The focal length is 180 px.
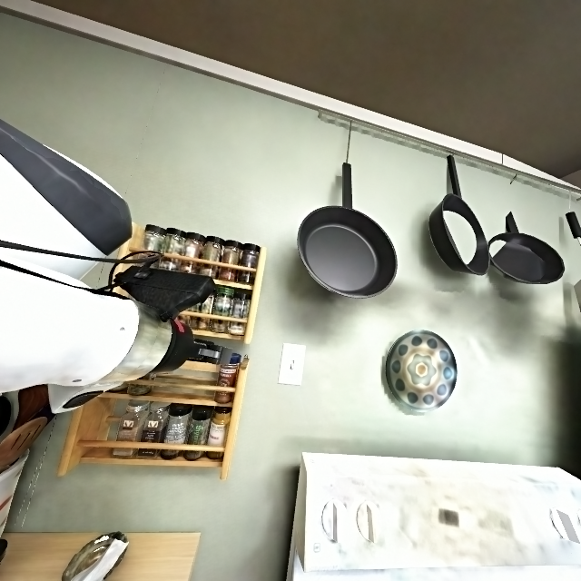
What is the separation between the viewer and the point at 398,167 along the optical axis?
0.651 metres

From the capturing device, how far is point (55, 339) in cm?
12.0

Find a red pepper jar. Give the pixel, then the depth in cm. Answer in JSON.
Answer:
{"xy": [149, 430], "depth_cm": 40.3}

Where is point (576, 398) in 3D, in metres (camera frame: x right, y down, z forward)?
(1.073, 0.404, 0.679)

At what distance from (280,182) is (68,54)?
699 mm

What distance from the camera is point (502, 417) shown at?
61.5cm

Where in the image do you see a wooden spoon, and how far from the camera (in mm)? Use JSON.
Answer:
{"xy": [9, 447], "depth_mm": 344}

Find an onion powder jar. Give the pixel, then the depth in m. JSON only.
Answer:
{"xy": [127, 422], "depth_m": 0.397}

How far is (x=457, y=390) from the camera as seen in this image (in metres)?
0.598

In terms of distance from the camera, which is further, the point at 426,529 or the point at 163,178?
the point at 163,178

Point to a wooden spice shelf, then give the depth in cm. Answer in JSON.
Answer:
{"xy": [85, 421], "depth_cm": 37.8}

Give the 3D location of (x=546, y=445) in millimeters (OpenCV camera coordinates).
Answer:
(899, 544, 635)

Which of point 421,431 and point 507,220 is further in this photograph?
point 507,220

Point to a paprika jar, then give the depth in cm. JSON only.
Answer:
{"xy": [225, 370], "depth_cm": 42.8}

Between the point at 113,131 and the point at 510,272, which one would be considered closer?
the point at 113,131

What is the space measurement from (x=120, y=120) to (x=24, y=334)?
2.446ft

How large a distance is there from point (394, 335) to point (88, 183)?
70.9 cm

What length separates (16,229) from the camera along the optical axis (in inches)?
5.45

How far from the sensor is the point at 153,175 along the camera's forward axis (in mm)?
521

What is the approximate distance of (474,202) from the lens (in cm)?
68.6

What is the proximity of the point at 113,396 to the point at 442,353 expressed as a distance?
0.892 meters

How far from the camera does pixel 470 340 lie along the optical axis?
0.624 metres
